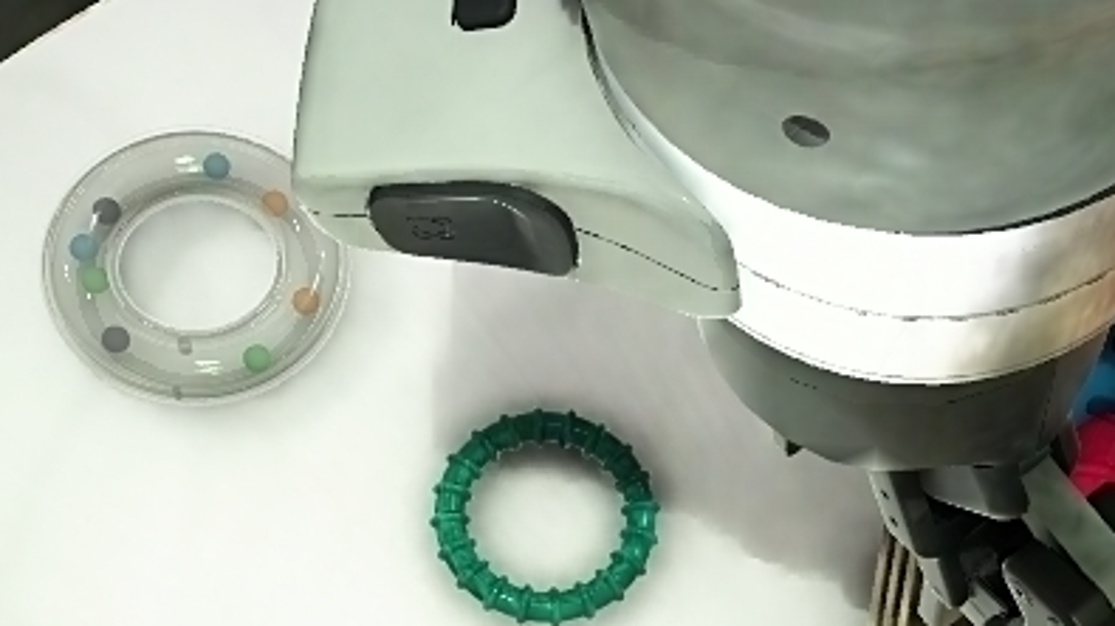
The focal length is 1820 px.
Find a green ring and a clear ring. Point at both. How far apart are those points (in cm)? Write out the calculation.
Green ring: at (464, 565), depth ≈ 49.5 cm
Clear ring: at (88, 218), depth ≈ 49.9 cm
Offset across the image ≈ 14.0 cm
Depth offset = 49.9 - 49.5 = 0.4 cm
Distance = sqrt(offset across the image^2 + depth offset^2) = sqrt(14.0^2 + 0.4^2) = 14.0 cm
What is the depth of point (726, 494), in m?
0.527
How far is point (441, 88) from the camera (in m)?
0.245
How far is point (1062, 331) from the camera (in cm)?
25.0
